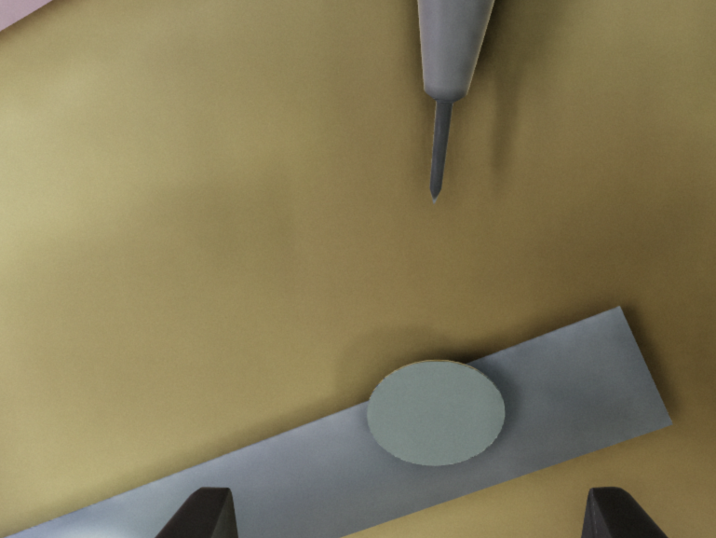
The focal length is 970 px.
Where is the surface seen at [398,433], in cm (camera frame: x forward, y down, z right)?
(11.4, 1.9, 0.5)

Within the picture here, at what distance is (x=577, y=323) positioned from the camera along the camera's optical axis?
4.19 inches

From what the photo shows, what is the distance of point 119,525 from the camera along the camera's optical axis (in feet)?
0.41

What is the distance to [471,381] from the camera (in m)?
0.11

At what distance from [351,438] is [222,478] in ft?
0.06

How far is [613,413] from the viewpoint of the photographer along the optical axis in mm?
113

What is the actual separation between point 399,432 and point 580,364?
2.2cm

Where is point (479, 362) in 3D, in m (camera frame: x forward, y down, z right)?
(0.110, 0.011, 0.014)

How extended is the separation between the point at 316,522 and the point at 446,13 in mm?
71

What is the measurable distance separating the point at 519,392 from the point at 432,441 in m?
0.01

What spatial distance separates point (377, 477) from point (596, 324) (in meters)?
0.03

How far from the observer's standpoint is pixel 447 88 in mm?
86

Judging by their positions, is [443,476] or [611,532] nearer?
[611,532]

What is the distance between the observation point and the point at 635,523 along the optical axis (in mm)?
77

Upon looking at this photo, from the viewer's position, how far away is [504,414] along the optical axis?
0.11 meters

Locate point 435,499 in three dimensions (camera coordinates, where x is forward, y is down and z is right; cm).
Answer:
(12.2, 2.9, 1.0)

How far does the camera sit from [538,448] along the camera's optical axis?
4.59 inches

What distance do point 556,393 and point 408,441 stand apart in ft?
0.06

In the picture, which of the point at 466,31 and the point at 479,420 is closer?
the point at 466,31

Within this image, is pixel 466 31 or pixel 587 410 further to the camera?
pixel 587 410

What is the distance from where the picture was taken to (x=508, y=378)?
11.1cm
